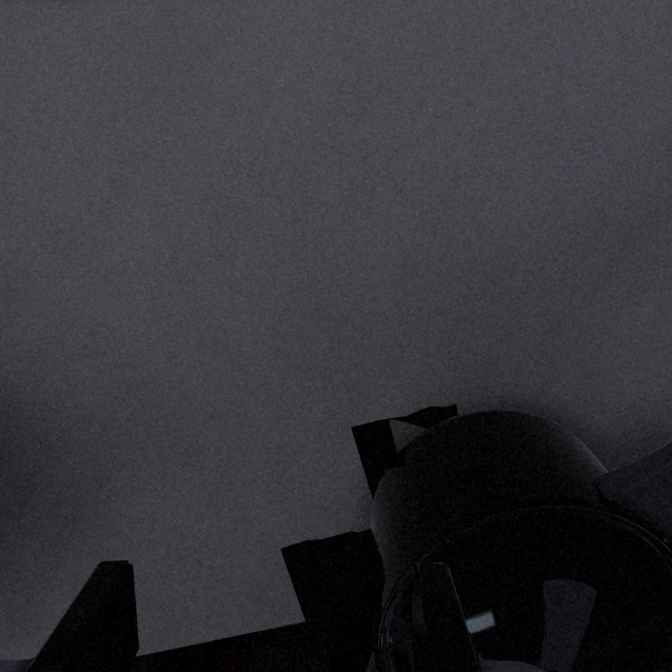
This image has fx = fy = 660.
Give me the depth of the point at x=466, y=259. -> Roughly 0.279 meters from the viewpoint.
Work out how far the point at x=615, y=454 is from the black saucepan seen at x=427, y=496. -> 0.117 meters
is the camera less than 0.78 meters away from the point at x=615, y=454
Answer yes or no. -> yes
